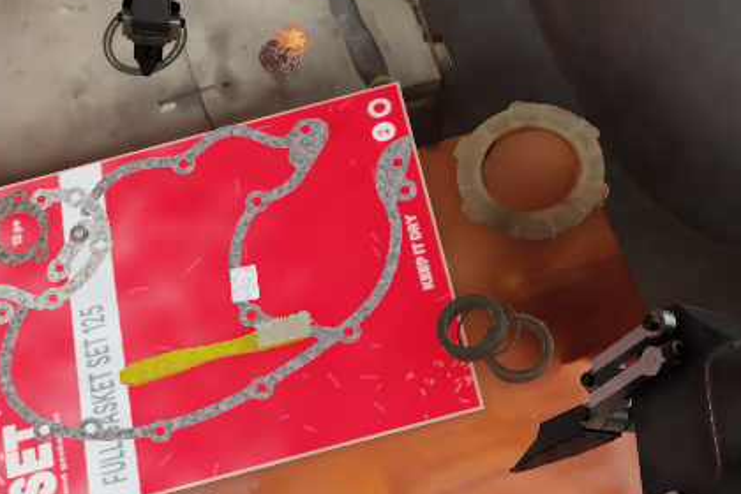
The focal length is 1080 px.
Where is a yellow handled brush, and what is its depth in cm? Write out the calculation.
Pixel: (154, 366)
Edge pixels: (120, 376), (310, 322)
Size in the image = √((310 − 120)² + (376 − 322)²) = 198 px
Physical size ≈ 11.9 cm
Distance = focal length × physical size / size in the image = 1080 × 11.9 / 198 = 64.9 cm
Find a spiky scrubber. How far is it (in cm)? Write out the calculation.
Pixel: (290, 36)
Edge pixels: (264, 68), (303, 30)
Size in the image = √((303 − 264)² + (68 − 30)²) = 54 px
Physical size ≈ 4.2 cm
Distance = focal length × physical size / size in the image = 1080 × 4.2 / 54 = 84.0 cm
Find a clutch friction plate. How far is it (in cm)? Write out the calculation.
Pixel: (498, 131)
Edge pixels: (459, 184), (603, 160)
Size in the image = √((603 − 459)² + (184 − 160)²) = 146 px
Physical size ≈ 9.1 cm
Distance = focal length × physical size / size in the image = 1080 × 9.1 / 146 = 67.3 cm
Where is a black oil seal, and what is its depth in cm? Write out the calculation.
Pixel: (470, 300)
Edge pixels: (440, 343), (502, 312)
Size in the image = √((502 − 440)² + (343 − 312)²) = 69 px
Physical size ≈ 4.0 cm
Distance = focal length × physical size / size in the image = 1080 × 4.0 / 69 = 62.6 cm
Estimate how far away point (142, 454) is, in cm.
63.1
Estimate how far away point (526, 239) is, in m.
0.660
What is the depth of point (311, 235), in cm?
67.1
